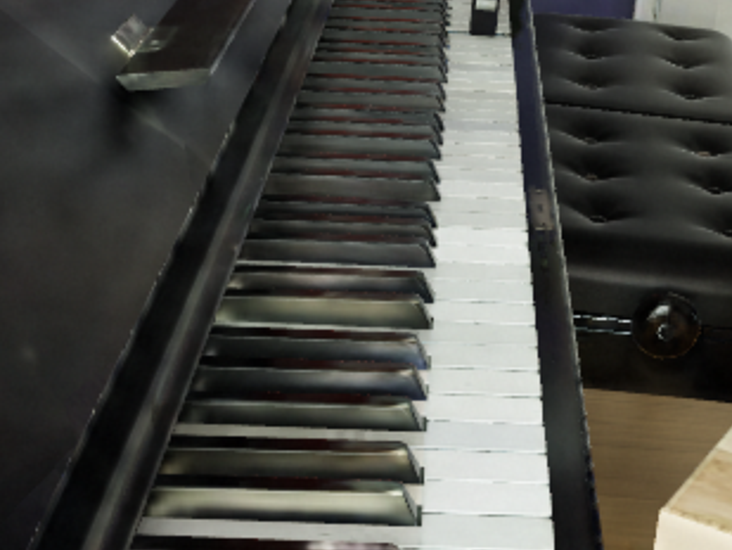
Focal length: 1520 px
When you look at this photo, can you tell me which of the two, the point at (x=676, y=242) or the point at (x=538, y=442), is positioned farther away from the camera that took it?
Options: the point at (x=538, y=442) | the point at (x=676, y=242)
the point at (x=676, y=242)
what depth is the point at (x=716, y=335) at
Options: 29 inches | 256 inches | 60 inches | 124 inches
60 inches
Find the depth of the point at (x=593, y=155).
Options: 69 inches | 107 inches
69 inches
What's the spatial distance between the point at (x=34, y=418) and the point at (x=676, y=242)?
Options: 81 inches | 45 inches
45 inches
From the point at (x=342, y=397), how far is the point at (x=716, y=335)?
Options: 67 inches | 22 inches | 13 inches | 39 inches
39 inches
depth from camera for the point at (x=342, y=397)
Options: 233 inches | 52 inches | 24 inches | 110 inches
24 inches
